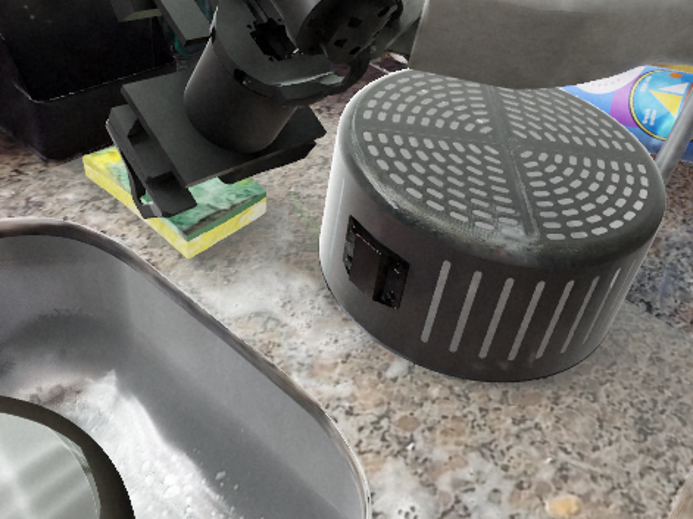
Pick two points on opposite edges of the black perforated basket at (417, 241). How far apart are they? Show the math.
Real size: about 18.4 cm
Edge pixels: (325, 201), (645, 256)
Size in pixels = sqrt((645 - 325)^2 + (256 - 201)^2) = 325 px
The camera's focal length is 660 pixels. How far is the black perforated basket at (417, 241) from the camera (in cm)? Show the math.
Depth = focal length * real size / size in pixels = 660 * 18.4 / 325 = 37.4 cm
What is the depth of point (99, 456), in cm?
36.2
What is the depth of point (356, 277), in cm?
37.5
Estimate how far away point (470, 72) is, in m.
0.328
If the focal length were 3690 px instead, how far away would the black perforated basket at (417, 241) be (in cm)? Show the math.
Depth = focal length * real size / size in pixels = 3690 * 18.4 / 325 = 208.9 cm
